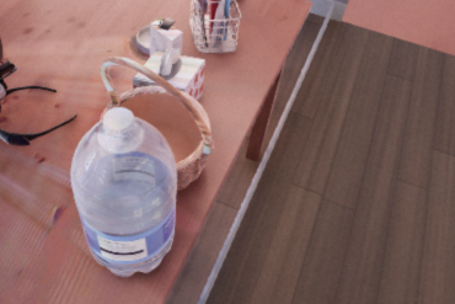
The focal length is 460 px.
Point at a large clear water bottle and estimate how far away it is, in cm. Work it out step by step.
Location: (127, 202)
Edges: (74, 196), (175, 196)
Apparent span = 175 − 74 = 101 px
True span ≈ 14.0 cm
Depth = focal length × true span ÷ apparent span = 460 × 14.0 ÷ 101 = 63.8 cm
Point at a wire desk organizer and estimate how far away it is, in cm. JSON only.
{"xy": [229, 47], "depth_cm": 114.5}
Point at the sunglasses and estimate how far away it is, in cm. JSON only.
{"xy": [4, 136], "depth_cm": 89.5}
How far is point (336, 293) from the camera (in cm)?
154.0
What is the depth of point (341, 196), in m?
1.789
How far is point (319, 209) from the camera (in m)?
1.742
